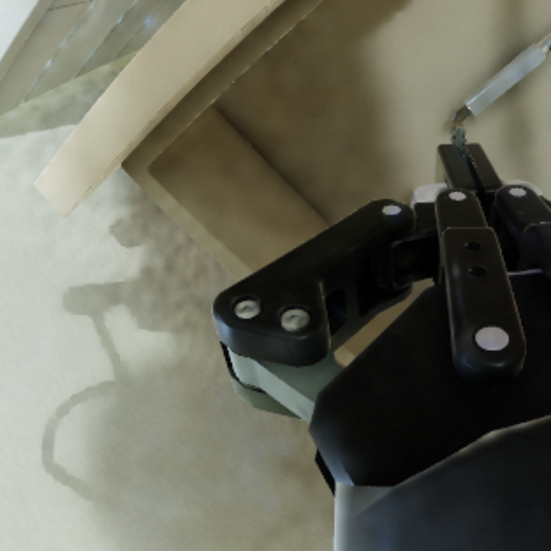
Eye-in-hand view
Which is farther away in this picture, the point at (x=187, y=354) or the point at (x=159, y=514)?
Answer: point at (x=187, y=354)
From this vantage point, how far off is the point at (x=404, y=180) (inches)? Leave out the unit.
Answer: 10.2
In three-dimensional space, how far apart are the point at (x=219, y=173) and the point at (x=404, y=180) (inches)? Leave out the unit.
Answer: 4.3
distance from camera to the point at (x=293, y=178) (inches)? Leave out the unit.
Answer: 10.6
